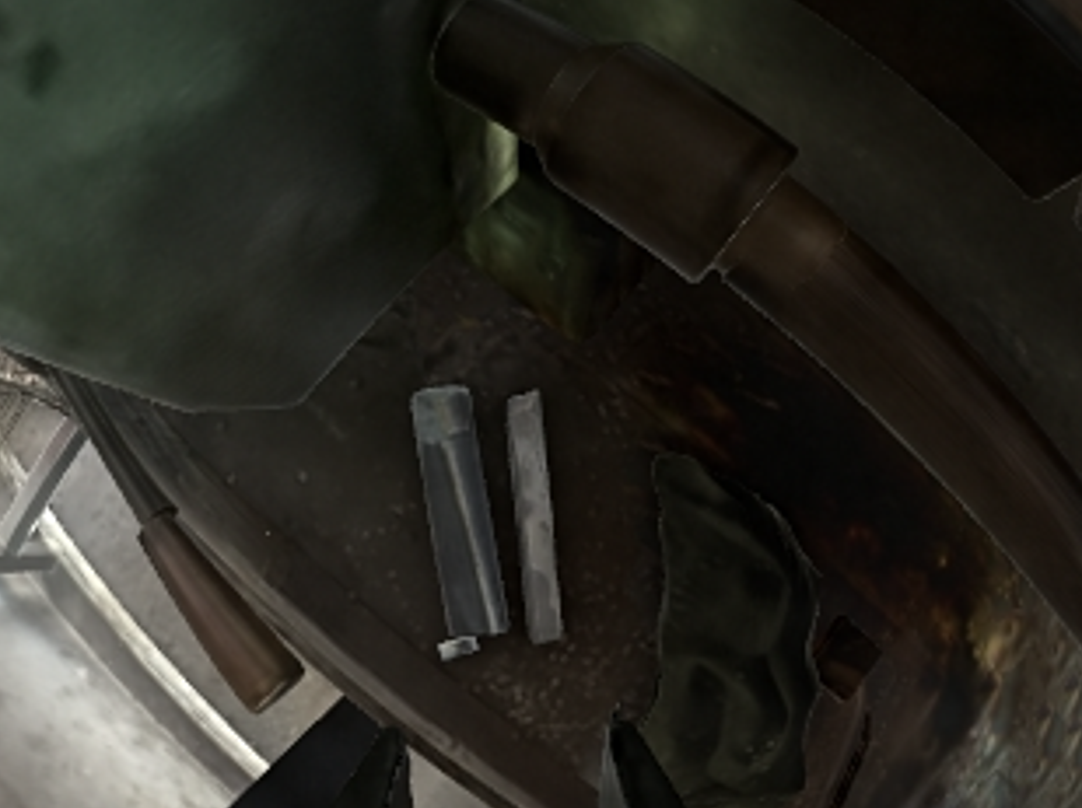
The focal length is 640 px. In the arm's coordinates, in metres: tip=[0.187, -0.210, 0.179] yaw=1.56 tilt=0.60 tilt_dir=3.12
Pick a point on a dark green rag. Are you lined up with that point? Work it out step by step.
Dark green rag: pixel (723, 557)
Spot straight below the gripper: (510, 620)
Error right in the picture ≈ 0.075 m
Error up in the picture ≈ 0.026 m
Picture right, in the arm's axes = (cos(yaw), sin(yaw)) = (cos(1.56), sin(1.56)) = (0.011, 1.000)
Picture up, in the arm's axes = (-sin(yaw), cos(yaw)) = (-1.000, 0.011)
Move = error right × picture right + error up × picture up = 0.075 × (0.011, 1.000) + 0.026 × (-1.000, 0.011) = (-0.025, 0.075) m
Goal = tip + move = (0.187, -0.210) + (-0.025, 0.075) = (0.162, -0.135) m
Length of the move = √((-0.025)² + 0.075²) = 0.079 m
Lined up (within 0.02 m)? 0.079 ≥ 0.02, so no
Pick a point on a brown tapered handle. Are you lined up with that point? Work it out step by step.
Brown tapered handle: pixel (225, 638)
Spot straight below the gripper: (510, 620)
Error right in the picture ≈ -0.058 m
Error up in the picture ≈ 0.011 m (measured parallel to the ground, though from here the point appears below the landing spot)
Picture right, in the arm's axes = (cos(yaw), sin(yaw)) = (cos(1.56), sin(1.56)) = (0.011, 1.000)
Picture up, in the arm's axes = (-sin(yaw), cos(yaw)) = (-1.000, 0.011)
Move = error right × picture right + error up × picture up = -0.058 × (0.011, 1.000) + 0.011 × (-1.000, 0.011) = (-0.012, -0.058) m
Goal = tip + move = (0.187, -0.210) + (-0.012, -0.058) = (0.175, -0.268) m
Length of the move = √((-0.012)² + (-0.058)²) = 0.059 m
Lined up (within 0.02 m)? 0.059 ≥ 0.02, so no
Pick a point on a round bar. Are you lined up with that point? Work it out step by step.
Round bar: pixel (456, 435)
Spot straight below the gripper: (510, 620)
Error right in the picture ≈ -0.020 m
Error up in the picture ≈ 0.069 m
Picture right, in the arm's axes = (cos(yaw), sin(yaw)) = (cos(1.56), sin(1.56)) = (0.011, 1.000)
Picture up, in the arm's axes = (-sin(yaw), cos(yaw)) = (-1.000, 0.011)
Move = error right × picture right + error up × picture up = -0.020 × (0.011, 1.000) + 0.069 × (-1.000, 0.011) = (-0.069, -0.019) m
Goal = tip + move = (0.187, -0.210) + (-0.069, -0.019) = (0.118, -0.229) m
Length of the move = √((-0.069)² + (-0.019)²) = 0.072 m
Lined up (within 0.02 m)? 0.072 ≥ 0.02, so no
